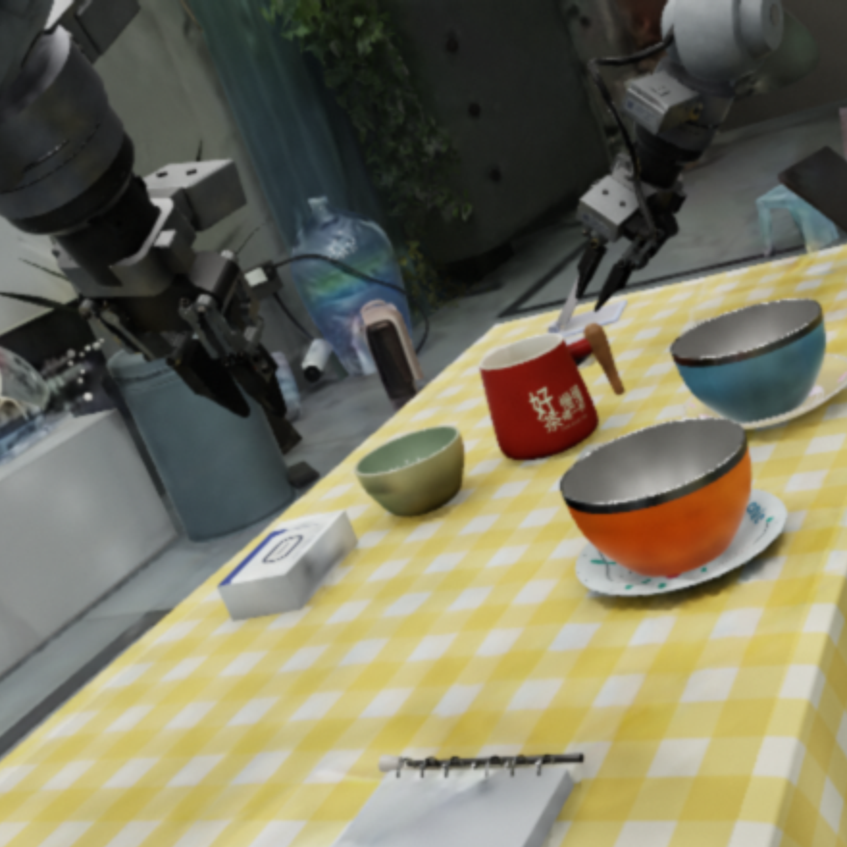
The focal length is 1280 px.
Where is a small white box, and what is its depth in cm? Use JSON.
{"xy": [299, 563], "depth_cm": 96.4}
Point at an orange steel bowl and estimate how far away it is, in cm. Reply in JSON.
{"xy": [632, 514], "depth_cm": 76.0}
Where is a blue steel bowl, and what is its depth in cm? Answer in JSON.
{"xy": [745, 374], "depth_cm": 96.1}
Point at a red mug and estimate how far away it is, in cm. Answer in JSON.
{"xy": [534, 374], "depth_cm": 106.4}
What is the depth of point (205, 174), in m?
0.677
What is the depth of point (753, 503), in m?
0.844
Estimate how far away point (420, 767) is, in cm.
66.7
